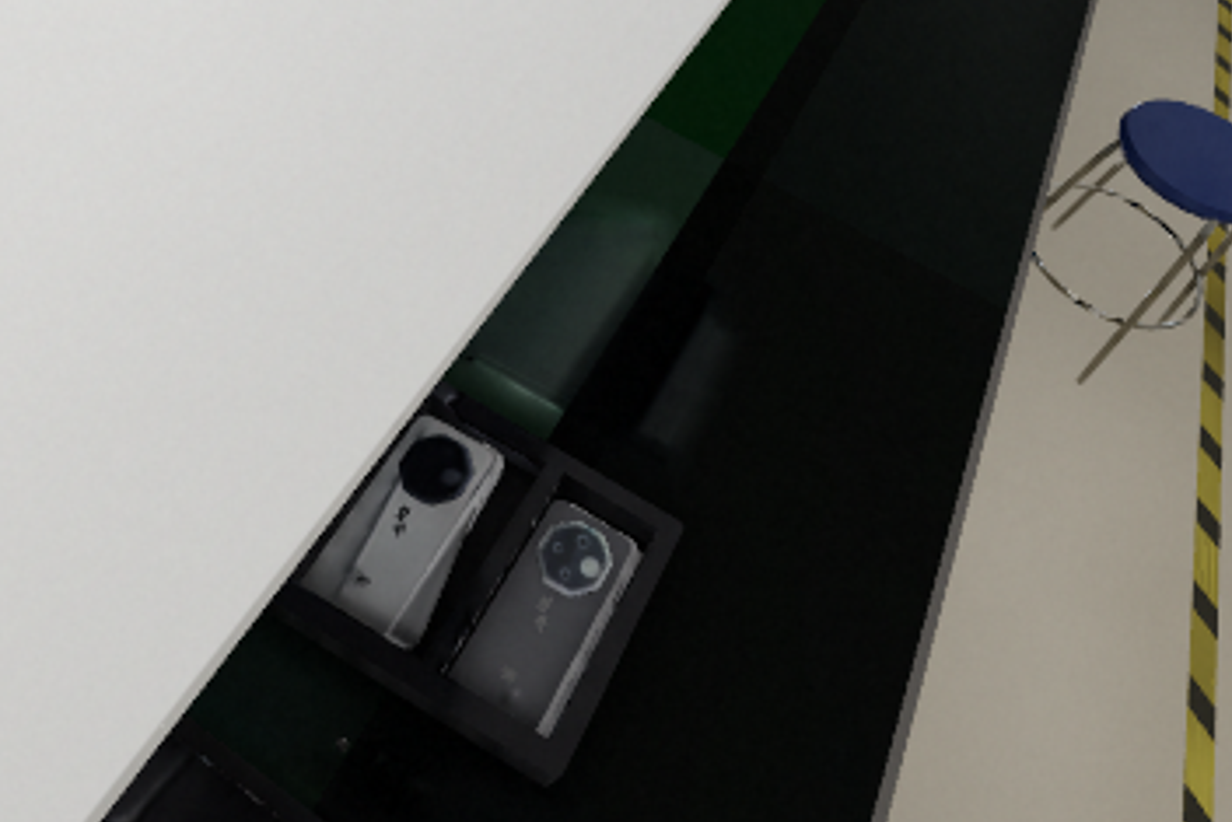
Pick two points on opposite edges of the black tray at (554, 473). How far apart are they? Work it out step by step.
Actual size ≈ 21.7 cm
Edge pixels: (408, 699), (563, 455)
Size in the image = √((563 − 408)² + (699 − 455)²) = 289 px
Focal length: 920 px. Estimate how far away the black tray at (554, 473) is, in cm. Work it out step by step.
Distance from the camera = focal length × actual size ÷ size in the image = 920 × 21.7 ÷ 289 = 69.1 cm
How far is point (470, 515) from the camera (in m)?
0.73
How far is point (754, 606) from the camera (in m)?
0.78
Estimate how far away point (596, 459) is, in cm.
82.2
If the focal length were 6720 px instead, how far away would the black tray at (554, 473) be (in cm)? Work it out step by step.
Distance from the camera = focal length × actual size ÷ size in the image = 6720 × 21.7 ÷ 289 = 504.6 cm
